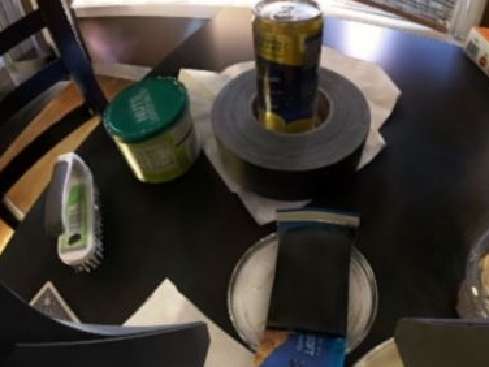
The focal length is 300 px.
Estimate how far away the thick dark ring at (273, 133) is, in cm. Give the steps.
Physical span ≈ 13.5 cm
Edges: (214, 135), (367, 132)
Span in pixels = √((367 - 214)² + (135 - 132)²) = 153 px
Distance = focal length · physical span / span in pixels = 300 · 13.5 / 153 = 26.5 cm
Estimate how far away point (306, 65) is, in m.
0.23
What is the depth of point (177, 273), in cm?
21.9
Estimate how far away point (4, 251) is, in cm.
20.7
